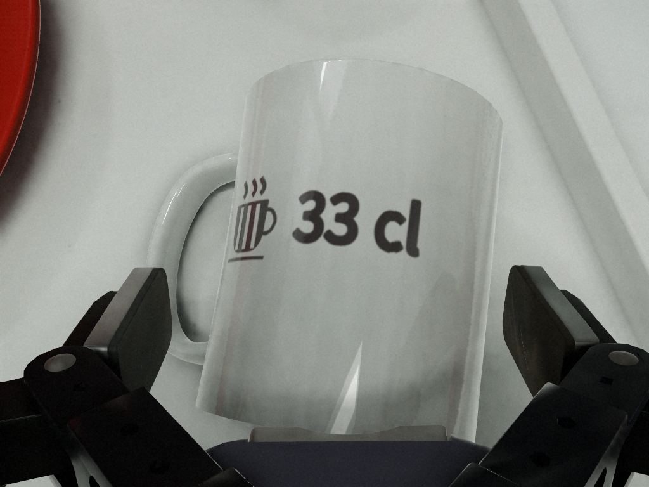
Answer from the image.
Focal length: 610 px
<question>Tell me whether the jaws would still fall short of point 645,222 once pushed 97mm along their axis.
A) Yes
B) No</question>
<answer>B)</answer>
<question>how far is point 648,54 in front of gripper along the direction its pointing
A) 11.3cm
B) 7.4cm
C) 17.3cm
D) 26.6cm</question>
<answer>A)</answer>
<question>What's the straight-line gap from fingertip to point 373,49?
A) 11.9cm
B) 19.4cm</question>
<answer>A)</answer>
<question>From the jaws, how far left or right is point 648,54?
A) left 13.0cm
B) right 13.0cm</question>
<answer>B)</answer>
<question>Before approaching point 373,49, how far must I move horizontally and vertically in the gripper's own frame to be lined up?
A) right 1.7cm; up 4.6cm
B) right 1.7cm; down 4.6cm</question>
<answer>A)</answer>
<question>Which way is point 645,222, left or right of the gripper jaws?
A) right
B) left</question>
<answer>A)</answer>
